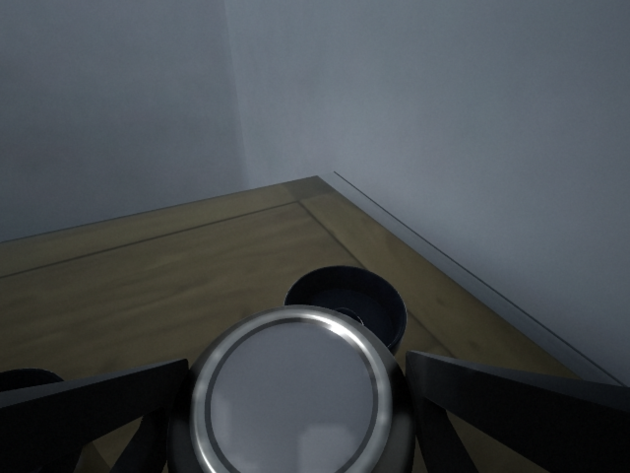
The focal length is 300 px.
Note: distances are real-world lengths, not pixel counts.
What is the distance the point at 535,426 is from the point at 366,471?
0.036m

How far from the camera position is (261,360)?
8.2cm

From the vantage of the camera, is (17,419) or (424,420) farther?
(424,420)

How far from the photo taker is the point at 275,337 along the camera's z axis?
0.088 metres

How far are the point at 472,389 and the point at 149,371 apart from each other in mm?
69

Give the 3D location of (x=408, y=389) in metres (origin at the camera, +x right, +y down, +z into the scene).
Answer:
(0.025, 0.041, 0.079)

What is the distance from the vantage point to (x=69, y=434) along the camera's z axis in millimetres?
48

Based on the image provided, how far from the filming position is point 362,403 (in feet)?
0.239

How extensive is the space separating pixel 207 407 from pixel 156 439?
1.5cm

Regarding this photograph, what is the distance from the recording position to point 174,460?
6.5 cm

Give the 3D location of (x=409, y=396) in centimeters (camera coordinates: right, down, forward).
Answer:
(2.4, 4.1, 7.7)

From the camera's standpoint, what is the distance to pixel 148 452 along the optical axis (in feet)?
0.229

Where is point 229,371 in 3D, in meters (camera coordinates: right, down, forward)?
(-0.023, 0.036, 0.080)

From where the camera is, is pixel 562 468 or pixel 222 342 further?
pixel 222 342

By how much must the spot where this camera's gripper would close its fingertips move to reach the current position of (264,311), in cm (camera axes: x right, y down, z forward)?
(-1.1, -1.8, 0.8)

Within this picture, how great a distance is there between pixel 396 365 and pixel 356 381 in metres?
0.014

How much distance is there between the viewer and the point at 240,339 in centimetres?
8.7

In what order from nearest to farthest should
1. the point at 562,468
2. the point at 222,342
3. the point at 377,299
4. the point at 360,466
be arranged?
the point at 562,468 → the point at 360,466 → the point at 222,342 → the point at 377,299

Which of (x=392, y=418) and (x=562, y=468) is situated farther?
(x=392, y=418)

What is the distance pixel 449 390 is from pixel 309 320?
4.3cm

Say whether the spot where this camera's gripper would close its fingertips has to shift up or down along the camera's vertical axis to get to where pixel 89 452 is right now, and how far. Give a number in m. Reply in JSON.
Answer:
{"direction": "down", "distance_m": 0.044}

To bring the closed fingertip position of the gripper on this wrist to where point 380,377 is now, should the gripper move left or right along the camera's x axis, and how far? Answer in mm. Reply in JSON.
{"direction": "right", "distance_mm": 22}

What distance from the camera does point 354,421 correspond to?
0.228 ft

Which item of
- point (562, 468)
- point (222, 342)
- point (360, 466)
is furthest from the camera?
point (222, 342)

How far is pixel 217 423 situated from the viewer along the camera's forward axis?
69 mm

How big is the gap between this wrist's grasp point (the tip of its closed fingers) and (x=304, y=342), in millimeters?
12
